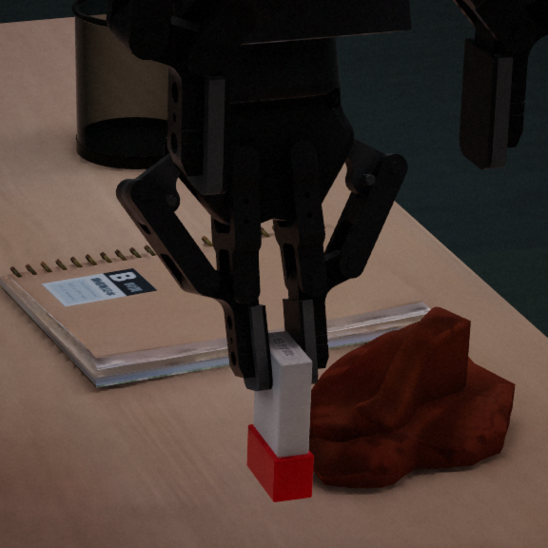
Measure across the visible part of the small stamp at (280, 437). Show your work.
Actual size ≈ 7.5 cm
Edges: (280, 332), (280, 501)
Apparent size = 501 − 332 = 169 px
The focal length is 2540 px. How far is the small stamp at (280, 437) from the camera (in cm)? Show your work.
Depth = focal length × actual size / apparent size = 2540 × 7.5 / 169 = 112.7 cm
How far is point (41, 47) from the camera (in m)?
1.91
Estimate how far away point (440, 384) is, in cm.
129.0
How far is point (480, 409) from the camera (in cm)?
128.8
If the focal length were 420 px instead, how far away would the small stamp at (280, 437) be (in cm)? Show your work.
Depth = focal length × actual size / apparent size = 420 × 7.5 / 169 = 18.6 cm
